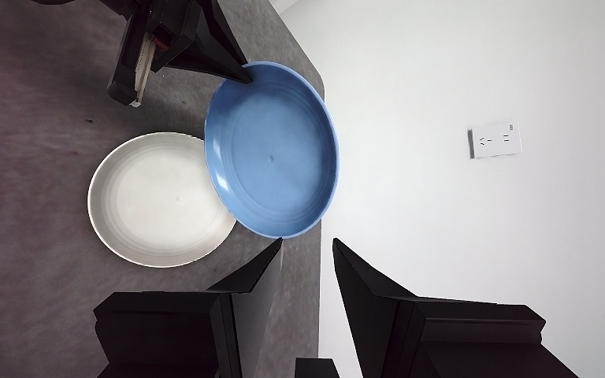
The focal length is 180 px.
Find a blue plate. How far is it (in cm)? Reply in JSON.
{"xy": [259, 128], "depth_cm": 22.4}
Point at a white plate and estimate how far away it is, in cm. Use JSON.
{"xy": [140, 213], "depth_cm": 24.7}
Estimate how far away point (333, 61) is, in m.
0.785
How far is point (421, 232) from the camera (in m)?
0.533
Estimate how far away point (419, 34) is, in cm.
60.8
